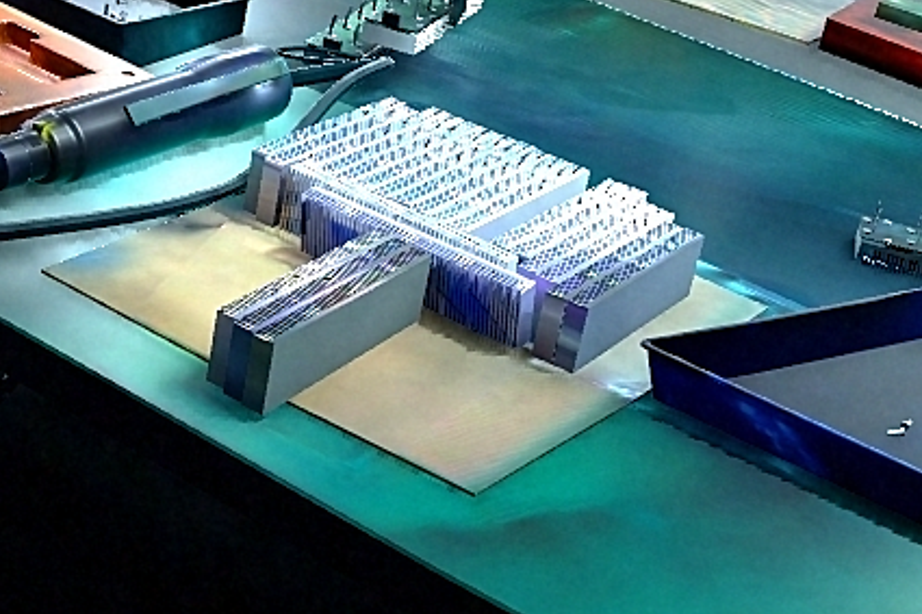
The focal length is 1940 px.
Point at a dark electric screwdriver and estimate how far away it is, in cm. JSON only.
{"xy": [172, 120], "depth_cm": 129.0}
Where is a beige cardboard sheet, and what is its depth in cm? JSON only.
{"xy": [480, 421], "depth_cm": 107.6}
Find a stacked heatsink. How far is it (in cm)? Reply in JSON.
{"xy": [560, 250], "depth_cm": 119.9}
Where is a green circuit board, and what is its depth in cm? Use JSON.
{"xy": [415, 14], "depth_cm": 147.2}
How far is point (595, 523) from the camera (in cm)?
101.0
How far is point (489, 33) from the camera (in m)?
1.706
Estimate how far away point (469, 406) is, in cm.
108.9
